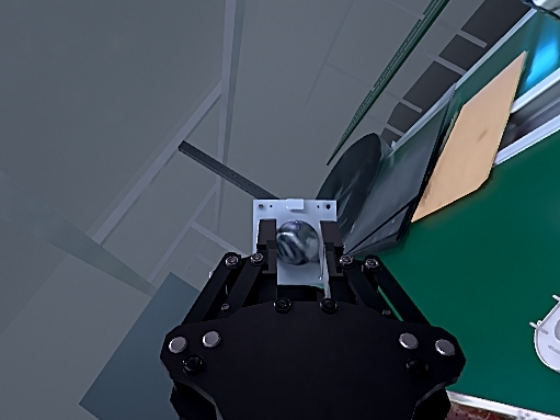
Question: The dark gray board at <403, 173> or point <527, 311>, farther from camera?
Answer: the dark gray board at <403, 173>

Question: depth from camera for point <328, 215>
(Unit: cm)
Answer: The camera is 19.6cm from point <328, 215>.

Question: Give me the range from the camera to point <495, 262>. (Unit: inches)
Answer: Depth: 22.9in.

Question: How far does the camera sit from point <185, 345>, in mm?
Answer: 123mm, roughly.

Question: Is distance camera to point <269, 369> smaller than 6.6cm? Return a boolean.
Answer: False

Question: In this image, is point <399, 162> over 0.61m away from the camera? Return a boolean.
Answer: True

